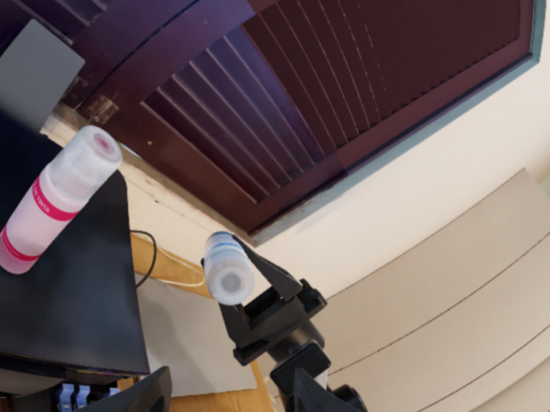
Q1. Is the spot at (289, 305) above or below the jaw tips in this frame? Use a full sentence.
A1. In the frame, the spot at (289, 305) is above the jaw tips.

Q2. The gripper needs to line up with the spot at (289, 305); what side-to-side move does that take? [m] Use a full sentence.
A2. The lateral move that lines the hand up with the spot at (289, 305) is 0.044 m right.

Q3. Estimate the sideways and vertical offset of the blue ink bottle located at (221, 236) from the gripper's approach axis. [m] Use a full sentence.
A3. The alignment correction needed for the blue ink bottle located at (221, 236) in the gripper frame is 0.019 m left and 0.025 m up.

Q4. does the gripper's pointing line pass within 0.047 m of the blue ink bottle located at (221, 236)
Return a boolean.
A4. True

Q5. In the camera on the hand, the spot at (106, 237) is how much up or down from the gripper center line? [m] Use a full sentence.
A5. On the wrist cam picture, the spot at (106, 237) is away from where the fingers aim, vertically, by 0.016 m up.

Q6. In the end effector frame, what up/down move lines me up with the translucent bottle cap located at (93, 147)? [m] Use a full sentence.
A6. The vertical component of the translucent bottle cap located at (93, 147)'s offset from the gripper axis, in the wrist image, is 0.108 m up.

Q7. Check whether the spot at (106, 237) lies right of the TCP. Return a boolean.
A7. False

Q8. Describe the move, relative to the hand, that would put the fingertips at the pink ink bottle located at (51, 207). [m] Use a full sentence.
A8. In gripper coordinates, the offset from the fingertips to the pink ink bottle located at (51, 207) is 0.112 m left, 0.075 m up and 0.047 m forward.

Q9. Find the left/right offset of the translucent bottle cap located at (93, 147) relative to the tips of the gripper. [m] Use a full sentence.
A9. The lateral move that lines the hand up with the translucent bottle cap located at (93, 147) is 0.078 m left.

